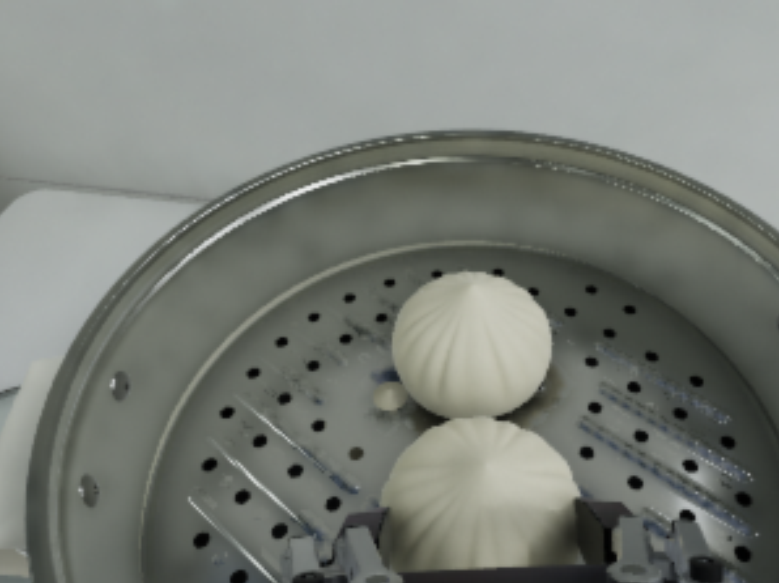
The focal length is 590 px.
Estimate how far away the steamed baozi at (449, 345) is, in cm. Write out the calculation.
True size ≈ 7.3 cm
Edge pixels: (392, 345), (550, 345)
Apparent size = 550 − 392 = 158 px
Distance = focal length × true size ÷ apparent size = 590 × 7.3 ÷ 158 = 27.3 cm
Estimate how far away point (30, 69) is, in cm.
51.6
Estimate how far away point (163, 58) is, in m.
0.488
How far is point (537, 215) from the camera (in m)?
0.334
